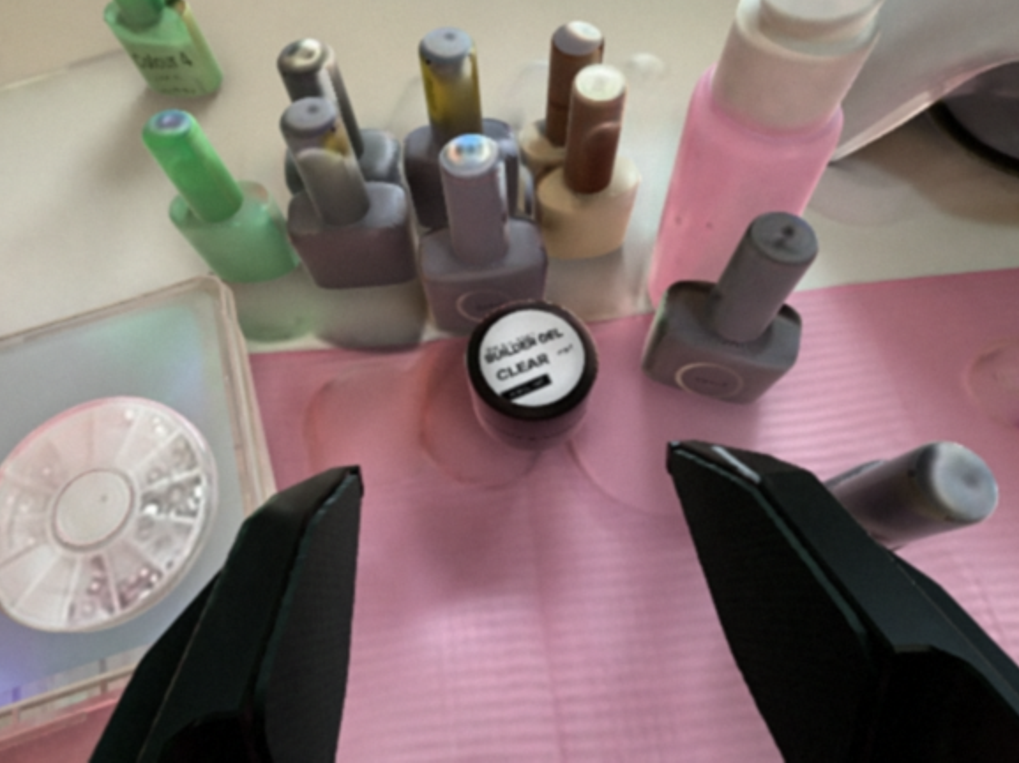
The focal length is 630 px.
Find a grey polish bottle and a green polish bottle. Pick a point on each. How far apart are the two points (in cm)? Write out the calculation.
Grey polish bottle: pixel (318, 242), depth ≈ 19.1 cm
Green polish bottle: pixel (226, 242), depth ≈ 19.7 cm
Gap in the image plane ≈ 3.1 cm
Depth gap = 19.7 − 19.1 = 0.6 cm
Total distance = √(gap in the image plane² + depth gap²) = √(3.1² + 0.6²) = 3.2 cm
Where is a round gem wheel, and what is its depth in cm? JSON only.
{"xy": [71, 557], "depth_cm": 15.2}
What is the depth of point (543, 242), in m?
0.187
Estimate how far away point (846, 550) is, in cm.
6.3
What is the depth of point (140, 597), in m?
0.147
